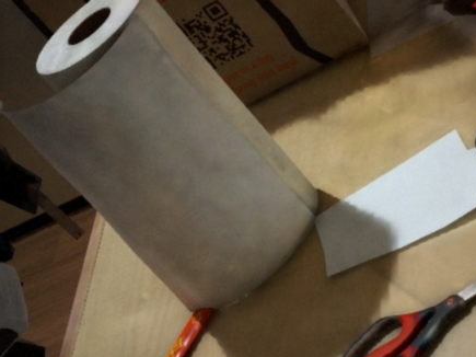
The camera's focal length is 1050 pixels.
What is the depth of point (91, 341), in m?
1.109
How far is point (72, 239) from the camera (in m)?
2.855
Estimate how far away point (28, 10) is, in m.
2.416
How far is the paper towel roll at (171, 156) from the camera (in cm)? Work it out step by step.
Real size ≈ 29.8 cm
Edges: (56, 31), (276, 270)
Size in pixels = √((276 - 56)² + (270 - 31)²) = 325 px
Depth = focal length · real size / size in pixels = 1050 · 29.8 / 325 = 96.3 cm
